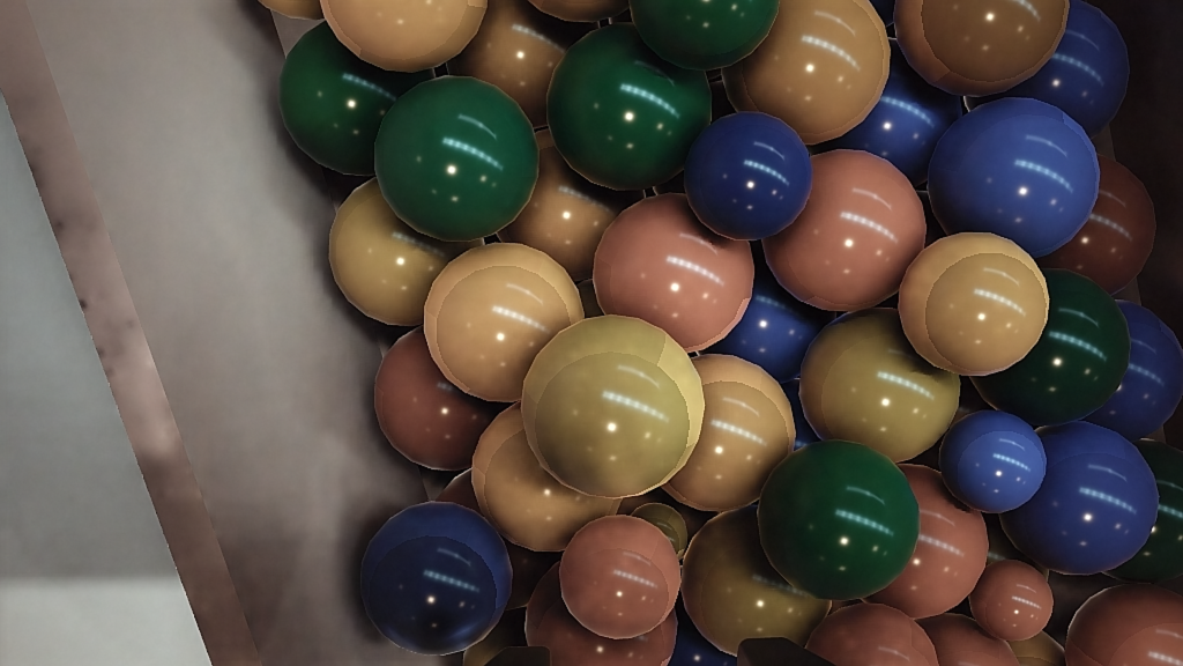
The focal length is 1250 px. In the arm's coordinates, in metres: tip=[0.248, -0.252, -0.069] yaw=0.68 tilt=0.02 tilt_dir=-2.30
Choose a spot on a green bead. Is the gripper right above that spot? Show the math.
Green bead: at (832, 503)
Where the gripper would land: (633, 614)
Gap right in the picture ≈ 0.020 m
Gap up in the picture ≈ 0.012 m
Picture right, in the arm's axes = (cos(yaw), sin(yaw)) = (cos(0.68), sin(0.68)) = (0.778, 0.629)
Picture up, in the arm's axes = (-sin(yaw), cos(yaw)) = (-0.629, 0.778)
Move = gap right · picture right + gap up · picture up = 0.020 · (0.778, 0.629) + 0.012 · (-0.629, 0.778) = (0.008, 0.022) m
Target = tip + move = (0.248, -0.252) + (0.008, 0.022) = (0.256, -0.230) m
Length of the move = √(0.008² + 0.022²) = 0.023 m
Lined up (within 0.02 m)? 0.023 ≥ 0.02, so no
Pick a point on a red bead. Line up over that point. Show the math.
Red bead: at (596, 575)
Where the gripper would land: (633, 614)
Gap right in the picture ≈ -0.003 m
Gap up in the picture ≈ 0.004 m
Picture right, in the arm's axes = (cos(yaw), sin(yaw)) = (cos(0.68), sin(0.68)) = (0.778, 0.629)
Picture up, in the arm's axes = (-sin(yaw), cos(yaw)) = (-0.629, 0.778)
Move = gap right · picture right + gap up · picture up = -0.003 · (0.778, 0.629) + 0.004 · (-0.629, 0.778) = (-0.005, 0.001) m
Target = tip + move = (0.248, -0.252) + (-0.005, 0.001) = (0.243, -0.251) m
Length of the move = √((-0.005)² + 0.001²) = 0.005 m
Lined up to begin with (within 0.02 m)? 0.005 < 0.02, so yes
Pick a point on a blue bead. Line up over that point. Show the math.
Blue bead: at (454, 571)
Where the gripper would land: (633, 614)
Gap right in the picture ≈ -0.018 m
Gap up in the picture ≈ 0.003 m
Picture right, in the arm's axes = (cos(yaw), sin(yaw)) = (cos(0.68), sin(0.68)) = (0.778, 0.629)
Picture up, in the arm's axes = (-sin(yaw), cos(yaw)) = (-0.629, 0.778)
Move = gap right · picture right + gap up · picture up = -0.018 · (0.778, 0.629) + 0.003 · (-0.629, 0.778) = (-0.016, -0.009) m
Target = tip + move = (0.248, -0.252) + (-0.016, -0.009) = (0.232, -0.261) m
Length of the move = √((-0.016)² + (-0.009)²) = 0.018 m
Lined up to begin with (within 0.02 m)? 0.018 < 0.02, so yes
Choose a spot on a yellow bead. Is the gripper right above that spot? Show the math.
Yellow bead: at (585, 429)
Where the gripper would land: (633, 614)
Gap right in the picture ≈ -0.005 m
Gap up in the picture ≈ 0.021 m
Picture right, in the arm's axes = (cos(yaw), sin(yaw)) = (cos(0.68), sin(0.68)) = (0.778, 0.629)
Picture up, in the arm's axes = (-sin(yaw), cos(yaw)) = (-0.629, 0.778)
Move = gap right · picture right + gap up · picture up = -0.005 · (0.778, 0.629) + 0.021 · (-0.629, 0.778) = (-0.017, 0.013) m
Target = tip + move = (0.248, -0.252) + (-0.017, 0.013) = (0.231, -0.239) m
Length of the move = √((-0.017)² + 0.013²) = 0.021 m
Lined up (within 0.02 m)? 0.021 ≥ 0.02, so no
